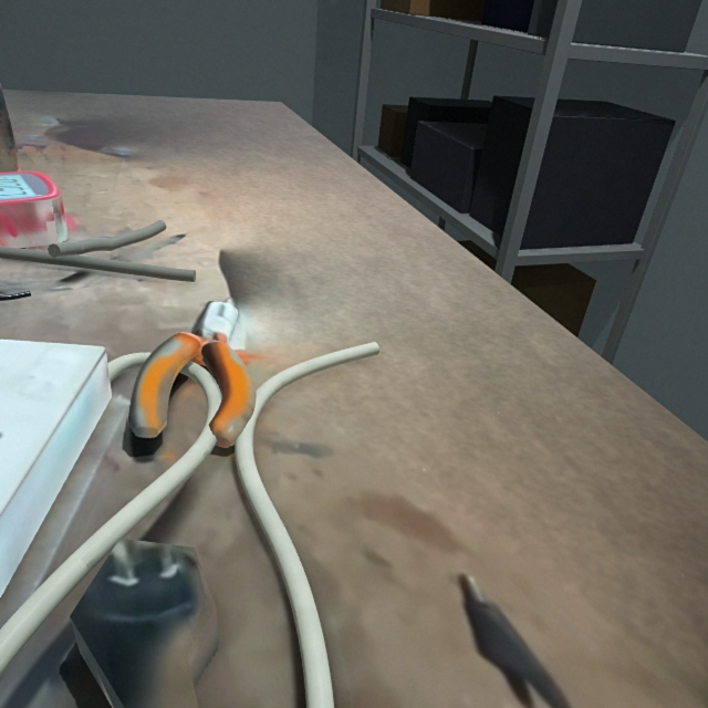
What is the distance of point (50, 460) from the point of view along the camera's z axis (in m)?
0.254

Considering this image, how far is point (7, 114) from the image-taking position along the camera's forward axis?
0.554 metres

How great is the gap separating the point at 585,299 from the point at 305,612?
5.179ft

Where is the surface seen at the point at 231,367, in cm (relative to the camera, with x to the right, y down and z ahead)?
(-6.7, 0.8, 33.5)

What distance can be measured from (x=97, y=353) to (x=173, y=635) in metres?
0.164

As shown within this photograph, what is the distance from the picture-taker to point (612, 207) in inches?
55.29

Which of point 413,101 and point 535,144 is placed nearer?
point 535,144

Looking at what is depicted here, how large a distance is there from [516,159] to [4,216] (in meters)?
1.133

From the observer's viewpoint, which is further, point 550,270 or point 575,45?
point 550,270

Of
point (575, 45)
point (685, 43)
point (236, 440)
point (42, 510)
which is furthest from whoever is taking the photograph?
point (685, 43)

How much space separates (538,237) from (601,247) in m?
0.190

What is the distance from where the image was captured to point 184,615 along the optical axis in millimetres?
199

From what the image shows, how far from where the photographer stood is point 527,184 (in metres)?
1.238

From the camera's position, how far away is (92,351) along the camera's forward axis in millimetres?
310

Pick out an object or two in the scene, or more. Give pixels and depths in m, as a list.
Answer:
- orange handled pliers (149, 388): 0.305 m

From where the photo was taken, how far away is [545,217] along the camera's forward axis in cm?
135.1

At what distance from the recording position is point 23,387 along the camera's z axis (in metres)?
0.279

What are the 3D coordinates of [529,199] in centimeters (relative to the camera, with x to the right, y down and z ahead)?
(36.3, -31.9, 125.9)
